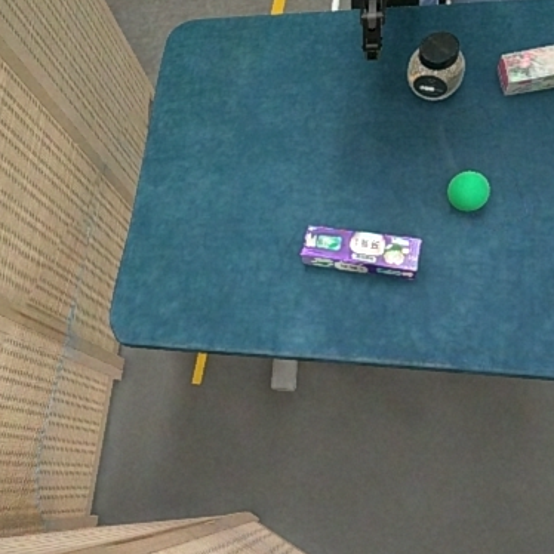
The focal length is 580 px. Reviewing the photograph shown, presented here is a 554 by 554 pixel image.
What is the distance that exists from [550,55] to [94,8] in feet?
4.083

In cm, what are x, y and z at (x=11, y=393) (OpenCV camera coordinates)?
(-57.9, 25.3, 122.4)

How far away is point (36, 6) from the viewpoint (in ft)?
4.352

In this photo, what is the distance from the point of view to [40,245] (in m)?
1.329

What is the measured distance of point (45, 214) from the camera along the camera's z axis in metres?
1.345

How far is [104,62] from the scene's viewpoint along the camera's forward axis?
5.543ft

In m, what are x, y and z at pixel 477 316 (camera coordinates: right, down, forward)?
(0.313, 0.061, 0.917)

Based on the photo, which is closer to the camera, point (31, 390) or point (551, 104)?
point (551, 104)

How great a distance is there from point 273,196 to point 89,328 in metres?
0.783

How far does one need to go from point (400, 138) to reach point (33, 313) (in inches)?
34.79

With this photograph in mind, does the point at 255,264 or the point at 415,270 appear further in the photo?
the point at 255,264

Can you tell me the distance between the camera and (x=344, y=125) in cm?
107.4

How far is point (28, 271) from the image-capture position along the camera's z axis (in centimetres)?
128.2

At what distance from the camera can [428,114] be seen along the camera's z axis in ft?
3.456

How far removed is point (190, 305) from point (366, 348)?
12.19 inches

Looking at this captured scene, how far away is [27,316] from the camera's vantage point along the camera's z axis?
4.173 ft

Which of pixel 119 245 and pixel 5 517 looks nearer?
pixel 5 517
